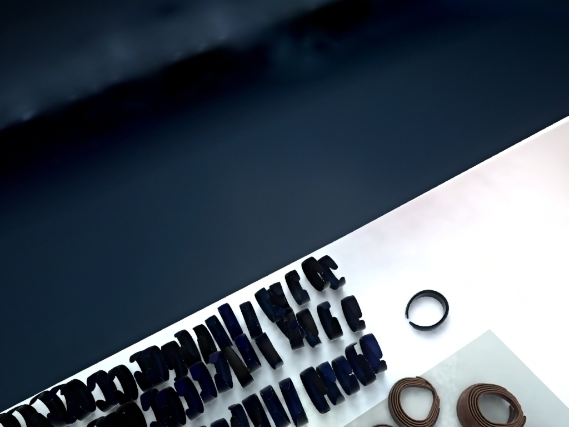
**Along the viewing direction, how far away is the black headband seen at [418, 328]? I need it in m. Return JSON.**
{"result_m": 1.31}

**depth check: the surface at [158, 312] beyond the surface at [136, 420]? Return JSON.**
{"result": true}

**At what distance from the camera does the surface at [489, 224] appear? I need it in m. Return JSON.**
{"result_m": 1.53}

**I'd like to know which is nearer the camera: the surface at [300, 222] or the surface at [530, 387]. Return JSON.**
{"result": "surface at [530, 387]"}

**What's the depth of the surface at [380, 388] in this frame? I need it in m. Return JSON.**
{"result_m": 1.24}

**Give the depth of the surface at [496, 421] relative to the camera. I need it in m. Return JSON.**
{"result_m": 1.17}

